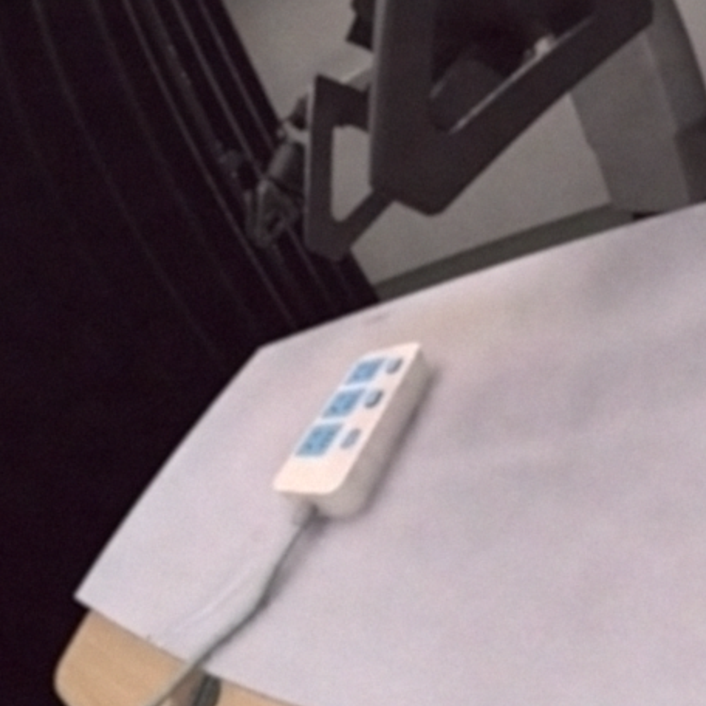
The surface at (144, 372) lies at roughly 1.313 m from the camera.
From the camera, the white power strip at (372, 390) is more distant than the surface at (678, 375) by 0.127 m.
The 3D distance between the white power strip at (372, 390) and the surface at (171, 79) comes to 1.743 m.
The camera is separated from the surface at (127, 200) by 1.414 m.
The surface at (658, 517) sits 0.154 m from the camera.
